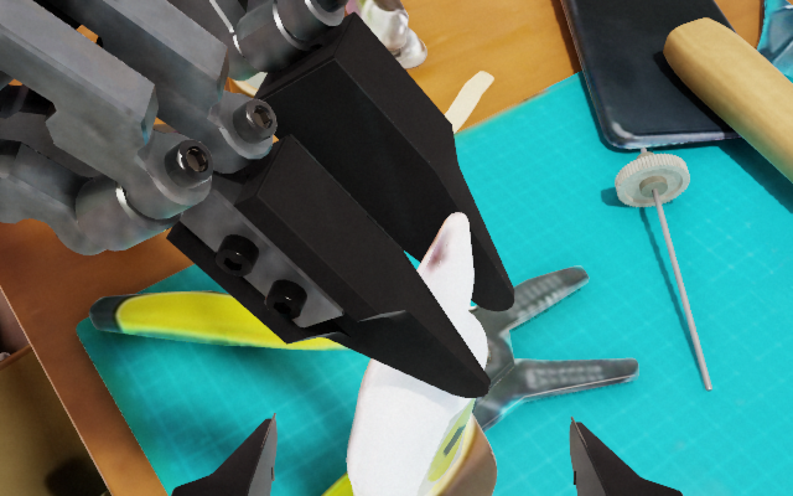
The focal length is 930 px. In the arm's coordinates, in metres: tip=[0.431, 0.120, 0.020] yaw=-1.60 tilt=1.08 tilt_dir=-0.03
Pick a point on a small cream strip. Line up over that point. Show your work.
Small cream strip: pixel (475, 87)
Where the gripper would land: (419, 483)
Gap right in the image ≈ 0.028 m
Gap up in the image ≈ 0.215 m
Image right, in the arm's axes = (cos(yaw), sin(yaw)) = (cos(-1.60), sin(-1.60)) = (-0.029, -1.000)
Image up, in the arm's axes = (-sin(yaw), cos(yaw)) = (1.000, -0.029)
Move = gap right × image right + gap up × image up = 0.028 × (-0.029, -1.000) + 0.215 × (1.000, -0.029) = (0.214, -0.034) m
Target = tip + move = (0.431, 0.120) + (0.214, -0.034) = (0.645, 0.086) m
Distance to move = √(0.214² + (-0.034)²) = 0.217 m
Lined up before moving (within 0.02 m)? 0.217 ≥ 0.02, so no
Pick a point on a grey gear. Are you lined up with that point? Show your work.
Grey gear: pixel (632, 181)
Where the gripper would land: (419, 483)
Gap right in the image ≈ 0.081 m
Gap up in the image ≈ 0.143 m
Image right, in the arm's axes = (cos(yaw), sin(yaw)) = (cos(-1.60), sin(-1.60)) = (-0.029, -1.000)
Image up, in the arm's axes = (-sin(yaw), cos(yaw)) = (1.000, -0.029)
Move = gap right × image right + gap up × image up = 0.081 × (-0.029, -1.000) + 0.143 × (1.000, -0.029) = (0.141, -0.085) m
Target = tip + move = (0.431, 0.120) + (0.141, -0.085) = (0.572, 0.035) m
Distance to move = √(0.141² + (-0.085)²) = 0.165 m
Lined up (within 0.02 m)? 0.165 ≥ 0.02, so no
